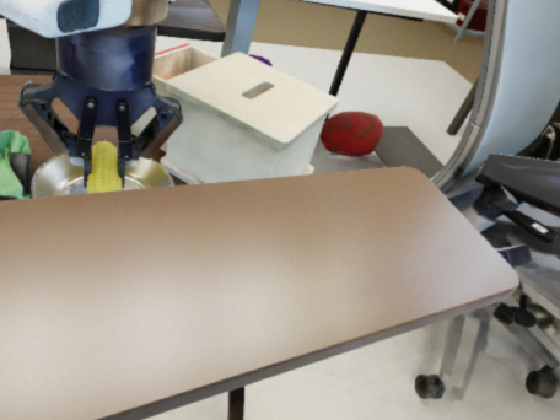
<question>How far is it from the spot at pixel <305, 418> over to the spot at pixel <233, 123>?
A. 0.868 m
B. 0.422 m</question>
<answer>A</answer>
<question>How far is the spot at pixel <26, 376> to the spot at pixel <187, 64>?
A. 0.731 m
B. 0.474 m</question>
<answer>B</answer>
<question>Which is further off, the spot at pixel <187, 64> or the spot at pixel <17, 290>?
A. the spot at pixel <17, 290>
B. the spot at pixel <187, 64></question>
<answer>B</answer>
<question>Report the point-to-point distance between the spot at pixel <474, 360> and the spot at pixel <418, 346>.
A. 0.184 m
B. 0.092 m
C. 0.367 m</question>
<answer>A</answer>
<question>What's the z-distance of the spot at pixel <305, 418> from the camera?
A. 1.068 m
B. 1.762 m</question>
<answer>A</answer>
